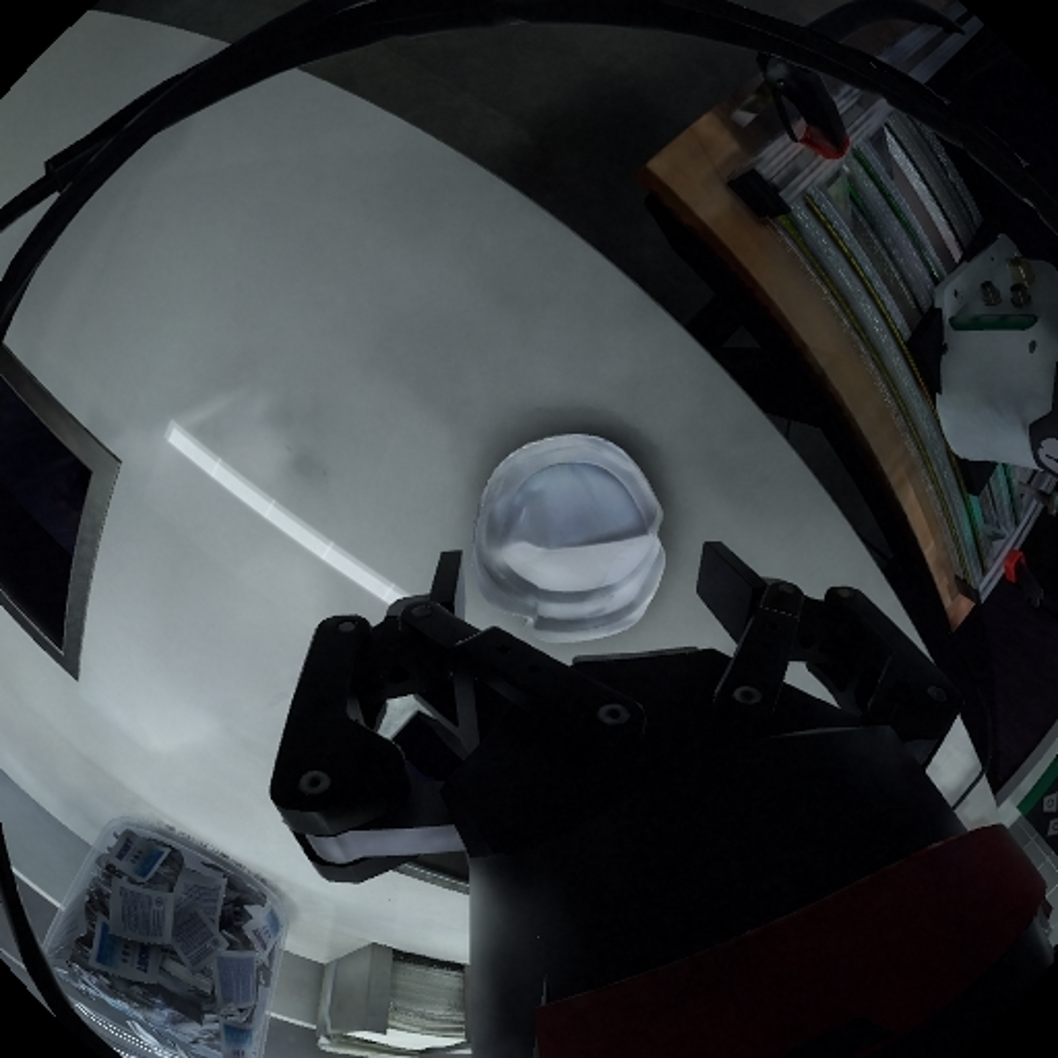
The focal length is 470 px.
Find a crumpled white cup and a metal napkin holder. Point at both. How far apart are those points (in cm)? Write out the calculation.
Crumpled white cup: pixel (577, 567), depth ≈ 19.4 cm
Metal napkin holder: pixel (366, 978), depth ≈ 30.5 cm
Difference in the image plane ≈ 48.8 cm
Depth difference = 30.5 − 19.4 = 11.1 cm
Distance = √(difference in the image plane² + depth difference²) = √(48.8² + 11.1²) = 50.0 cm
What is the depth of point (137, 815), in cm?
26.3
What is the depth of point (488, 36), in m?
0.675
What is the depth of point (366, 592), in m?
0.203
